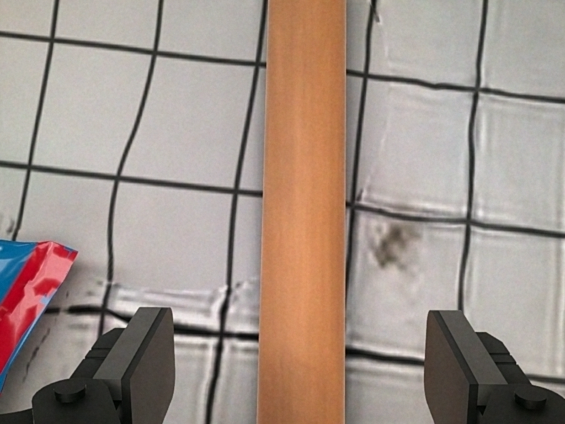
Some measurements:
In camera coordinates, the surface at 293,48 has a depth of 21 centimeters.
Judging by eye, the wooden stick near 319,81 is 21 centimeters from the camera.
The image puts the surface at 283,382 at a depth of 19 centimeters.
